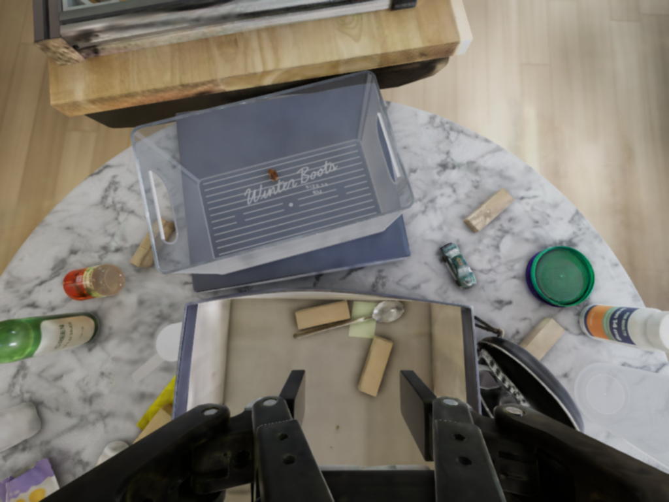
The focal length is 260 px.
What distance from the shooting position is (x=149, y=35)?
377 mm

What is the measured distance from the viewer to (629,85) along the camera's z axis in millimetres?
1254

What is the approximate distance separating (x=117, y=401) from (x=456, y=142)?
640mm

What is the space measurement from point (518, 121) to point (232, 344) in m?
1.508

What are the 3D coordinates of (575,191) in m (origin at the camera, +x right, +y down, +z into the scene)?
(1.082, -0.266, 1.190)

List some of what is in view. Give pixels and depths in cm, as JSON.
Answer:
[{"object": "wooden block", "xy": [370, 367], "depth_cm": 36.6}, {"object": "green lid", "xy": [554, 278], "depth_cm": 39.0}, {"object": "clear plastic container", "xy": [327, 139], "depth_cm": 37.1}, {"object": "white pill bottle", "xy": [598, 319], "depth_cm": 36.1}, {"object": "green bottle", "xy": [38, 332], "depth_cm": 31.0}, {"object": "blue box lid", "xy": [371, 250], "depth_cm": 37.4}]

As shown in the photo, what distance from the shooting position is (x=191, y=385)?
11.61 inches

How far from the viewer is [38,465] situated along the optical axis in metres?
0.353

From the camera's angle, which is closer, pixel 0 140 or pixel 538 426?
pixel 538 426

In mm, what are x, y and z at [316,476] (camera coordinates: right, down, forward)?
(-4, 44, 52)

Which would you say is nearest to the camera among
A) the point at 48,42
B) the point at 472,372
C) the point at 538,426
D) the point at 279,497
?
the point at 279,497

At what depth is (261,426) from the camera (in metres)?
0.069

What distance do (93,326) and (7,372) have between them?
0.474 ft

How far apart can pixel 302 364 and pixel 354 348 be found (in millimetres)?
79

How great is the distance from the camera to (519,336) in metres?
0.389

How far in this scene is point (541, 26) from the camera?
1.293 metres

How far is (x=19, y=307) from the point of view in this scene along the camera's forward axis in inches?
15.51

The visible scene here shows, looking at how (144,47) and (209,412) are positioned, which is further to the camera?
(144,47)
